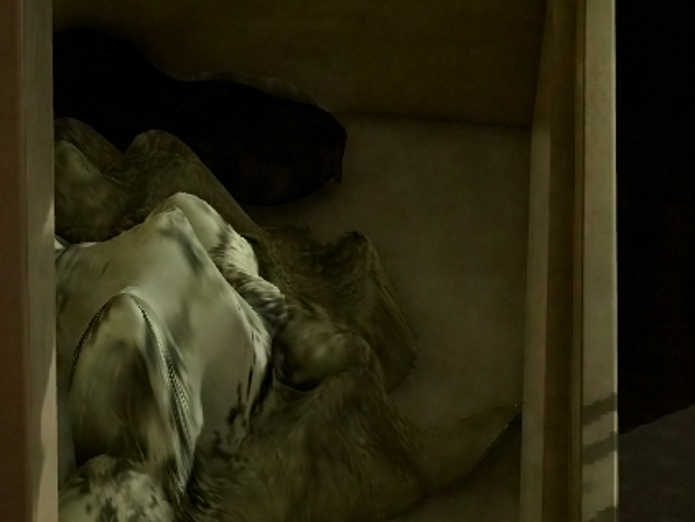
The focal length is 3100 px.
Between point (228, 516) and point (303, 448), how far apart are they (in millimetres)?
58

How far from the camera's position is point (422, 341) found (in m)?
1.710

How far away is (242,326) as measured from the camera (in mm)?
1574

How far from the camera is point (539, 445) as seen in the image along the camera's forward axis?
57.27 inches

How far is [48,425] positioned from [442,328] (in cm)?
52.4

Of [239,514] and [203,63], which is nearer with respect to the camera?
[239,514]

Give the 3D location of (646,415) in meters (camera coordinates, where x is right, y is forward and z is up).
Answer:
(0.171, 1.774, -0.089)

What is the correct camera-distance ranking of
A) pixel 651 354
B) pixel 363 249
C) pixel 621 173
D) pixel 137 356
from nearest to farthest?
1. pixel 137 356
2. pixel 363 249
3. pixel 651 354
4. pixel 621 173

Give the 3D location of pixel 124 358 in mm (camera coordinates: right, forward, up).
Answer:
(-109, 1519, -48)

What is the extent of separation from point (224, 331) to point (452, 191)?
0.299 metres

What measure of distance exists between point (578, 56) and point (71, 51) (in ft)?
1.102

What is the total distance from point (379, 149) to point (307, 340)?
29.7cm

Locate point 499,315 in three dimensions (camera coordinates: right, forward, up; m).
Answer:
(0.085, 1.735, -0.030)

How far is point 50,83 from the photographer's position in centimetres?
114.9

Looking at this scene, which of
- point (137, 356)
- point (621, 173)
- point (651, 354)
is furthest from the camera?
point (621, 173)

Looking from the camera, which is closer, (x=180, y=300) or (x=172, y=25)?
(x=180, y=300)

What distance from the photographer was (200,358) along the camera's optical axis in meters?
1.569

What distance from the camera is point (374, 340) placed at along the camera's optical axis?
166.8cm

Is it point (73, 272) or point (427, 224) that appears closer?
point (73, 272)

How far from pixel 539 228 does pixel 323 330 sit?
145 millimetres

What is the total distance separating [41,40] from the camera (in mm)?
1119

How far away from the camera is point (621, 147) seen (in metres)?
1.998

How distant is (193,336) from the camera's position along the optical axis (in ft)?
5.131
